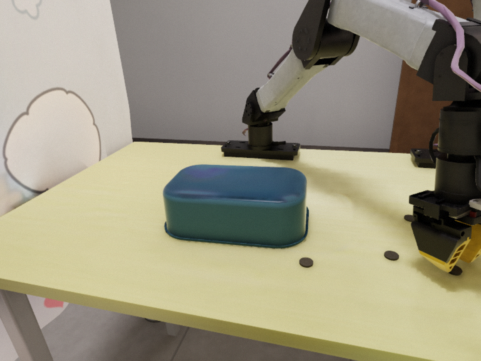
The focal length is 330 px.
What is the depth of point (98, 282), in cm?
43.6
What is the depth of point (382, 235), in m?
0.51
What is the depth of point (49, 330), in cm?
129.1
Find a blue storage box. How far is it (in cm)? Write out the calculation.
Location: (272, 193)
Endpoints: (164, 203), (308, 208)
Apparent size = √((308 − 164)² + (208 − 203)²) = 144 px
Real size ≈ 21.9 cm
Distance from the camera = focal length × real size ÷ apparent size = 330 × 21.9 ÷ 144 = 50.2 cm
